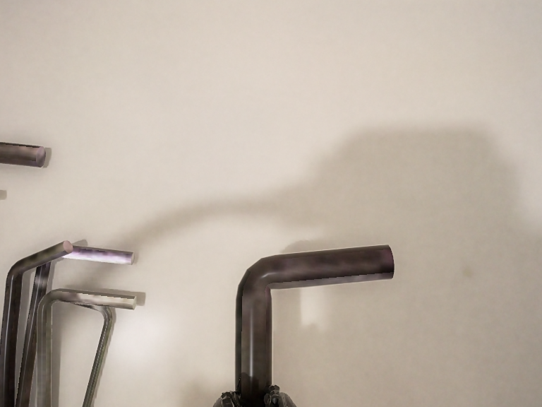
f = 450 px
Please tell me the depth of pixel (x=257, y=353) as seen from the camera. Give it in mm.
About 91 mm

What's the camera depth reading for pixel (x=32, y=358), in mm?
About 127 mm

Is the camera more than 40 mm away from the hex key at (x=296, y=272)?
Yes

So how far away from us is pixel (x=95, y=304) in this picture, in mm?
About 127 mm

